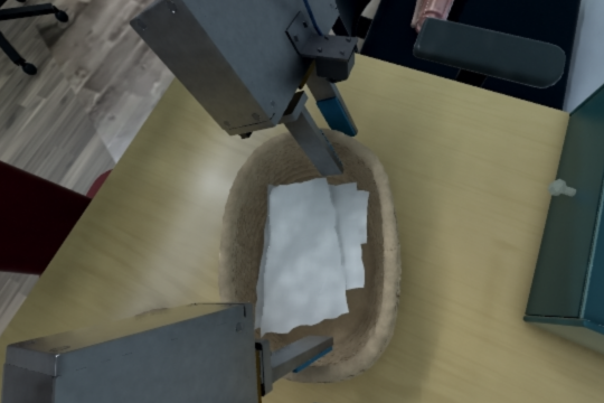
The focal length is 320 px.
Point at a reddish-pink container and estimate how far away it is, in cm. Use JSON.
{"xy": [425, 8], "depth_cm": 72.8}
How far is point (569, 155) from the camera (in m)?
0.331
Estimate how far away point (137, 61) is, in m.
1.439
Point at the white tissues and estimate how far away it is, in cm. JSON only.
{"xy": [318, 226], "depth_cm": 28.1}
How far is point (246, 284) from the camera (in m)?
0.306
